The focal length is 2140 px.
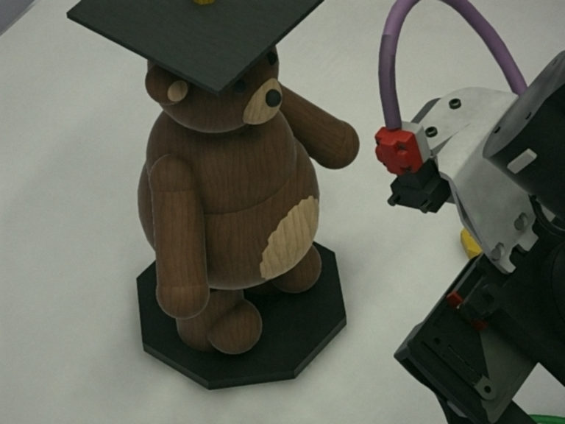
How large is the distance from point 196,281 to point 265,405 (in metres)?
0.116

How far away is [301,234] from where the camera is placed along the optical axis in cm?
121.4

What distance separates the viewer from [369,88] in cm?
143.8

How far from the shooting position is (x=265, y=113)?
114.9 centimetres

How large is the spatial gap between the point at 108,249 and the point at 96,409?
0.126m

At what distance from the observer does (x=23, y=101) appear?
1450 millimetres

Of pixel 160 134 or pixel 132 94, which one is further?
pixel 132 94

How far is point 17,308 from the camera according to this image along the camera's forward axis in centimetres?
132.7

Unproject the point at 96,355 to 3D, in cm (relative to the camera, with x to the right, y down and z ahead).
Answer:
(-11.2, 8.7, 129.8)

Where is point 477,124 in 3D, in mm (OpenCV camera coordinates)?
(84, -38, 919)

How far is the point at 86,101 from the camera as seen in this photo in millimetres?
1446

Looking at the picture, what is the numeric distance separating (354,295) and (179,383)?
4.86 inches

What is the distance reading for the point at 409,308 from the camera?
1308 mm

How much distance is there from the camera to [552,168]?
2.708 feet

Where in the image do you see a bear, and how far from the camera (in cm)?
(221, 230), 119.5 cm

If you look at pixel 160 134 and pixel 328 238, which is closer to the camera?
pixel 160 134

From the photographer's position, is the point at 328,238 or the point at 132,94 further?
the point at 132,94
